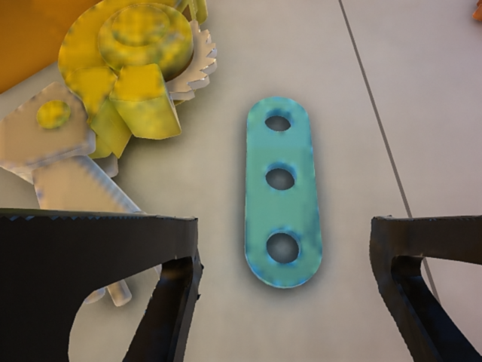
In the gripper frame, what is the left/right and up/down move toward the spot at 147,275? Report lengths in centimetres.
5.3 centimetres to the left, 3.6 centimetres down
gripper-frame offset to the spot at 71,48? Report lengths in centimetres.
9.8 centimetres to the left, 6.6 centimetres up, 8.5 centimetres forward
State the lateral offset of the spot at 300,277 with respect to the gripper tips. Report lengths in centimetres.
1.3 centimetres to the right
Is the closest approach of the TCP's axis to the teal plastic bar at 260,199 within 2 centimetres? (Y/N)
Y
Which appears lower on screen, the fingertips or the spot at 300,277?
the spot at 300,277
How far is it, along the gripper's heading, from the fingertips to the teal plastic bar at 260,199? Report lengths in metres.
0.059 metres
